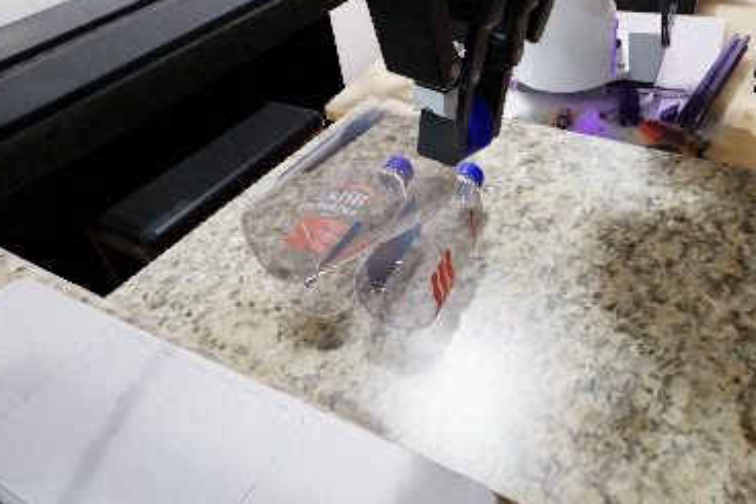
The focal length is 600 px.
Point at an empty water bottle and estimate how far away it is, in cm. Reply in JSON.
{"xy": [389, 192], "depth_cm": 29.0}
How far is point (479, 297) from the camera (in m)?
0.491
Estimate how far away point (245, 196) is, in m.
0.640
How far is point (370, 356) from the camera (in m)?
0.455
